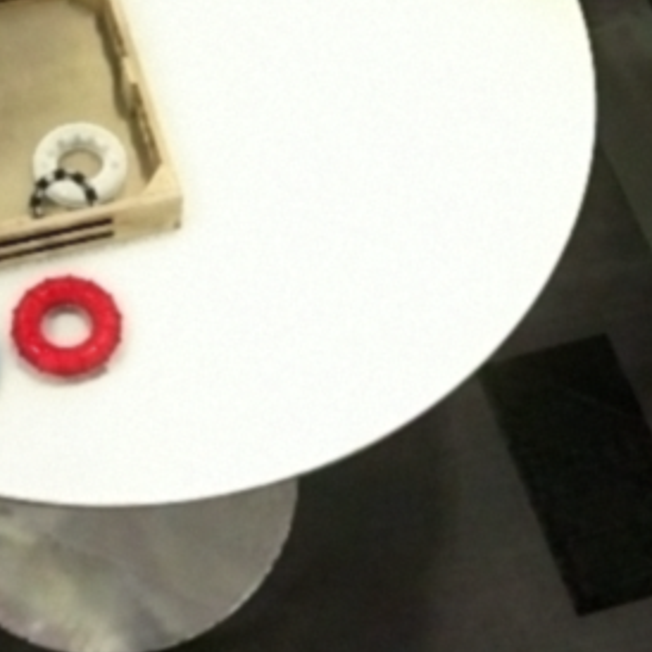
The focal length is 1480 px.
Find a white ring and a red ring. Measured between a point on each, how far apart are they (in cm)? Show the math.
White ring: at (89, 139), depth ≈ 133.0 cm
Red ring: at (108, 327), depth ≈ 124.8 cm
Difference in the image plane ≈ 17.7 cm
Depth difference = 133.0 − 124.8 = 8.2 cm
Distance = √(difference in the image plane² + depth difference²) = √(17.7² + 8.2²) = 19.5 cm
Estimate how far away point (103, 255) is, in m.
1.31
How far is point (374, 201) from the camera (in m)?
1.33
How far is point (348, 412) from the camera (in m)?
1.25
